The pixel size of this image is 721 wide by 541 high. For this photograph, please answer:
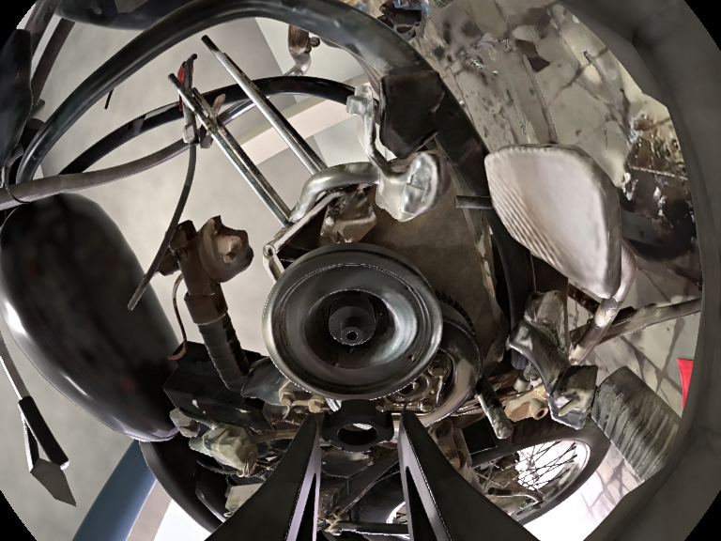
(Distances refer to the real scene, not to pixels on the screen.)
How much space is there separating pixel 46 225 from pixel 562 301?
548 millimetres

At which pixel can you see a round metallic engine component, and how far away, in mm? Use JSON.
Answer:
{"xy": [337, 283], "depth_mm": 156}

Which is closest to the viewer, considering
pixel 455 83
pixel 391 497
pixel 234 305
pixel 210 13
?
pixel 210 13

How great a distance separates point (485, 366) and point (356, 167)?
232mm

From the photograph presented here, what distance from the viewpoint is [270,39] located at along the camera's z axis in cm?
122.9

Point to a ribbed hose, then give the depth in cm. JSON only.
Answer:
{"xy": [236, 370], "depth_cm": 29.3}

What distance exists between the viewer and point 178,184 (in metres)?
1.483

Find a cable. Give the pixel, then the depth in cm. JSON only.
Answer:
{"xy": [159, 258], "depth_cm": 22.6}

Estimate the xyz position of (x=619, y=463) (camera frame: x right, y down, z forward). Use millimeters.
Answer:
(663, 495, 411)

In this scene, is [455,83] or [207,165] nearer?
[455,83]

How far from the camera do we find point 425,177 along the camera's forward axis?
0.127 metres

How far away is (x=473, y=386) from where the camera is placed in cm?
21.2

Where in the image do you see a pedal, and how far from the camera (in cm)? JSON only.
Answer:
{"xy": [565, 200], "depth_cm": 5.5}

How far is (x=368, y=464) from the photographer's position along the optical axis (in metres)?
0.284

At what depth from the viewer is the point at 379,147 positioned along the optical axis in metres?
1.450

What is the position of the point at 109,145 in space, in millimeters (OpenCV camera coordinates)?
(-340, -170, 263)

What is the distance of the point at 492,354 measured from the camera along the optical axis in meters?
0.259

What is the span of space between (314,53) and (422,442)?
1.744 meters

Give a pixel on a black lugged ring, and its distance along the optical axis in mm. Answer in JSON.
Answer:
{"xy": [365, 412], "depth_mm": 83}

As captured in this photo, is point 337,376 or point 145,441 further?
point 145,441

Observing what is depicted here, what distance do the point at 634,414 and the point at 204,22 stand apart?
1.083 ft

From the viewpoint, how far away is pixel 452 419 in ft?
0.937
